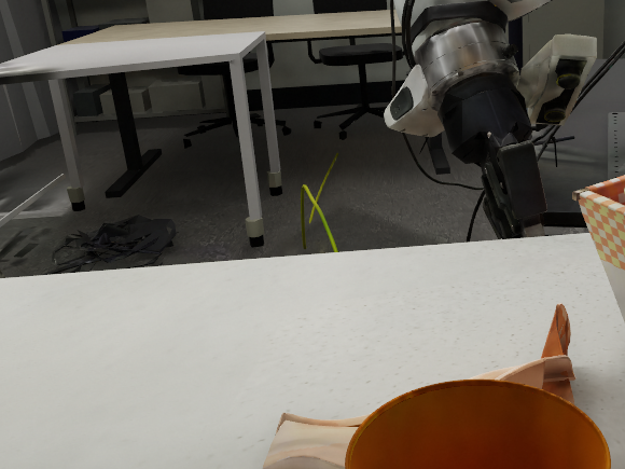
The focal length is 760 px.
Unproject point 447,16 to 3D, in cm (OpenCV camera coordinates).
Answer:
(11.7, -18.9, 65.2)

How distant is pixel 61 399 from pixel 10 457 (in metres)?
0.050

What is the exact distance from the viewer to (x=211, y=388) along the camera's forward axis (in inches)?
17.02

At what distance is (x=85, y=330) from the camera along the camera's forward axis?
1.708 feet

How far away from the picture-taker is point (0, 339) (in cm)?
52.4

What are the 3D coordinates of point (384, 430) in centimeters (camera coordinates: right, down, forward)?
(2.4, 6.5, 25.3)

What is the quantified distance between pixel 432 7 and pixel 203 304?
325 mm

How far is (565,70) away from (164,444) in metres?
0.444

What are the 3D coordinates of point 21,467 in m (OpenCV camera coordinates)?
(-0.135, 0.110, 0.389)

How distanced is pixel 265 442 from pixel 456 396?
0.474 feet

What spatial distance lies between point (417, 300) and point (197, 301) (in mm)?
151

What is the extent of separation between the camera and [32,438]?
411 mm

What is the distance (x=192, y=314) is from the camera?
524 millimetres

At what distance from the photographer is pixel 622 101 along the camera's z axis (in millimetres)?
1441

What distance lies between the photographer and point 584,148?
3.802ft

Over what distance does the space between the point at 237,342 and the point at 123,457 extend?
4.42 inches

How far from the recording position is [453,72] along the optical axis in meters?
0.643

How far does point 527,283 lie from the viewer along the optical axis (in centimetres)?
50.6
